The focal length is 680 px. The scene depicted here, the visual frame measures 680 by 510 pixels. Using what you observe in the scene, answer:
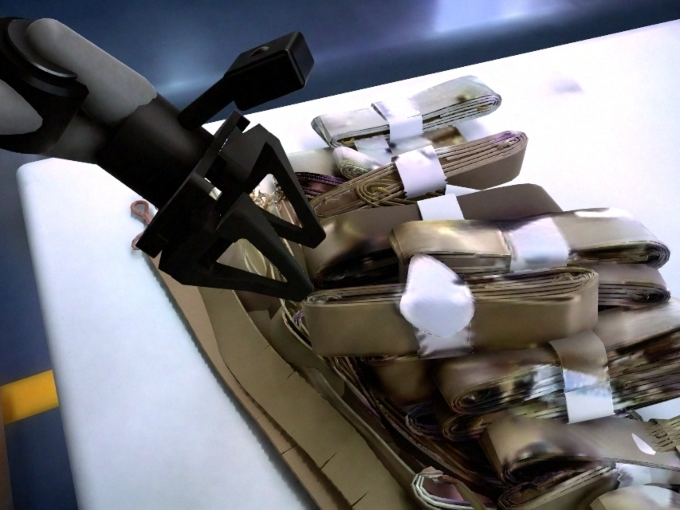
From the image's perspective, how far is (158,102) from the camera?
39.9cm

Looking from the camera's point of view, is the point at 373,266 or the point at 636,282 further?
the point at 373,266

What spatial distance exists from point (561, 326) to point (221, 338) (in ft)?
0.89

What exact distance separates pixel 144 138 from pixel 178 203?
0.148ft

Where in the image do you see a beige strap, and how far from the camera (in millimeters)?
(294, 404), 514 millimeters

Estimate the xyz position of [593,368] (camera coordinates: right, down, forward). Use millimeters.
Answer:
(164, 74, 441)

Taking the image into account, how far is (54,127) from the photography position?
0.37m

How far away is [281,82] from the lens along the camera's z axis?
0.36 m

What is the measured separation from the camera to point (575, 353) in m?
0.44

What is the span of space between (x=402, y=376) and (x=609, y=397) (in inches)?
5.46

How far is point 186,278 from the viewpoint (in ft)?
1.32

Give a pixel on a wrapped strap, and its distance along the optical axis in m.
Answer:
(497, 379), 0.443 m

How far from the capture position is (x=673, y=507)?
0.41m

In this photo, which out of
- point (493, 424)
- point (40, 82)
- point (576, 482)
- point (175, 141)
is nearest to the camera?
point (40, 82)

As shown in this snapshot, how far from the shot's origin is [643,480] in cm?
45.0

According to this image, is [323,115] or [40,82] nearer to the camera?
[40,82]

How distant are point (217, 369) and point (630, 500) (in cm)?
31.2

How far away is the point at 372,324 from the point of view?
472mm

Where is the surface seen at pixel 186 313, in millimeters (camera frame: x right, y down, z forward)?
(-130, 50, 581)
